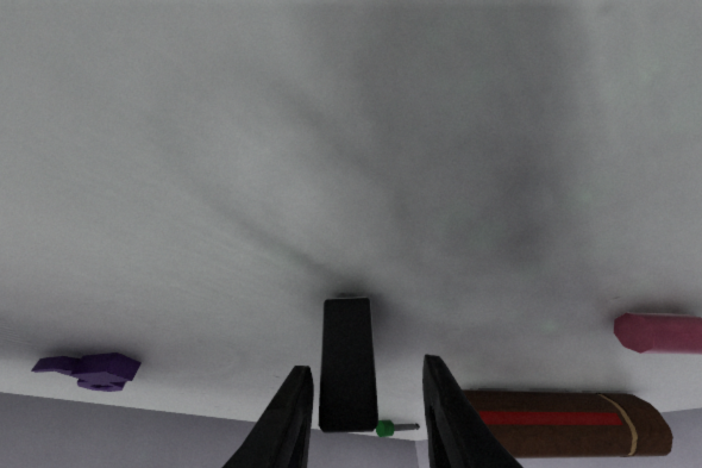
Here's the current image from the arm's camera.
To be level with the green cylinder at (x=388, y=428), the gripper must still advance 4.5 inches.
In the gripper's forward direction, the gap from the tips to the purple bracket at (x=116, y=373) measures 1.2 inches.
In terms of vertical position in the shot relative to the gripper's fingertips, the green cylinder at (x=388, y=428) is further down.
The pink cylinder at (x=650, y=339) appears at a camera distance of 4.3 inches.
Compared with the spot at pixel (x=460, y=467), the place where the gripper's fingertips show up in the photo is higher.
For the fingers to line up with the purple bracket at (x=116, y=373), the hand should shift 5.2 inches to the left.
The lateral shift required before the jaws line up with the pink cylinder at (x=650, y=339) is 4.9 inches to the right.
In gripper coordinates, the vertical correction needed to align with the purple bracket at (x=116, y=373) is 1.6 inches down.
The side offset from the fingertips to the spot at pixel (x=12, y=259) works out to 4.5 inches to the left.
